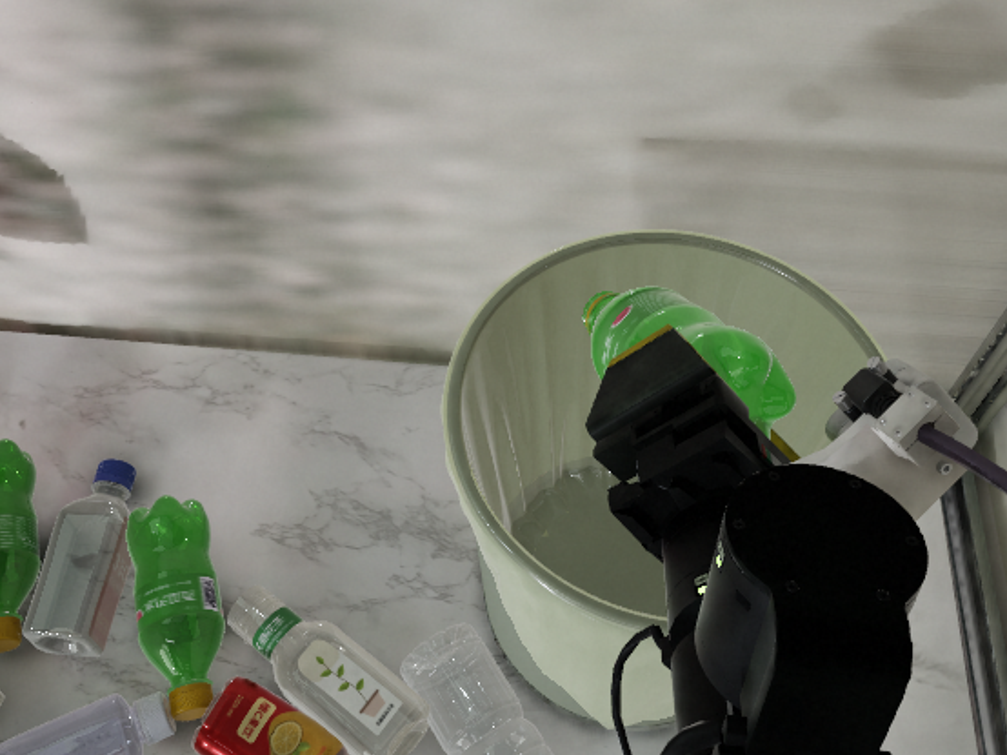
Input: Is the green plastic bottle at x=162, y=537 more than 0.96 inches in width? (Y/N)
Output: Y.
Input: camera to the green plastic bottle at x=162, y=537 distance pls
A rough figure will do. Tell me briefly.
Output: Approximately 32 inches.
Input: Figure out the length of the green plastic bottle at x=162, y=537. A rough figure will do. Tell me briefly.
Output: Around 6 inches long.
